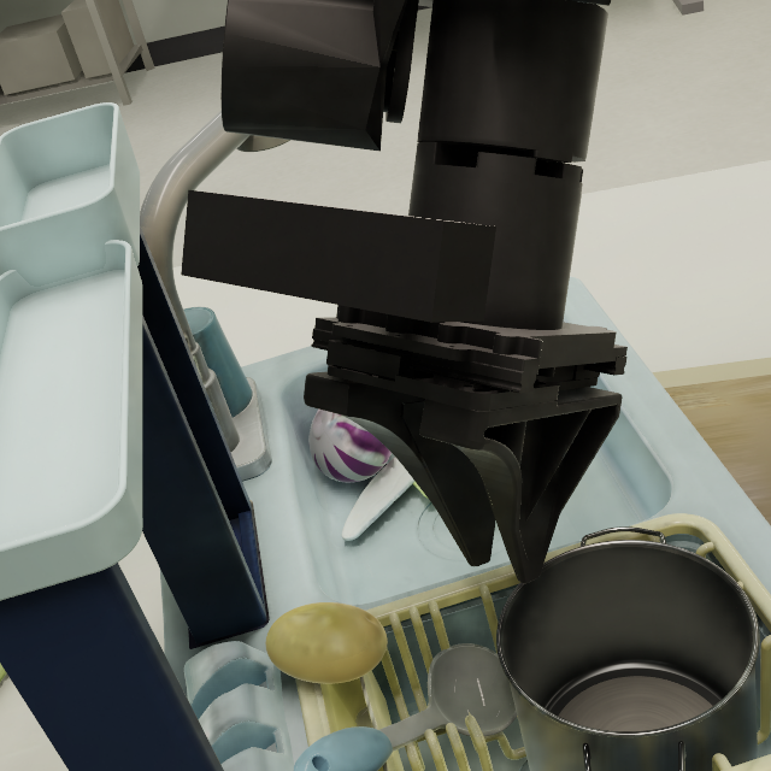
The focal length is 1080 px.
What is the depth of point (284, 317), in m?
0.919
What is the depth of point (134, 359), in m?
0.303
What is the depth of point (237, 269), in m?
0.304
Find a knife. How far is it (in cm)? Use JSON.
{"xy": [369, 504], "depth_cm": 61.0}
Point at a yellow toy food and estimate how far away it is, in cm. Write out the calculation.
Pixel: (347, 640)
Opposite edges: (265, 643), (386, 643)
Span in the image = 386 - 265 = 121 px
Actual span: about 4.9 cm
Distance from the camera = focal length * actual span / span in the image = 1080 * 4.9 / 121 = 43.7 cm
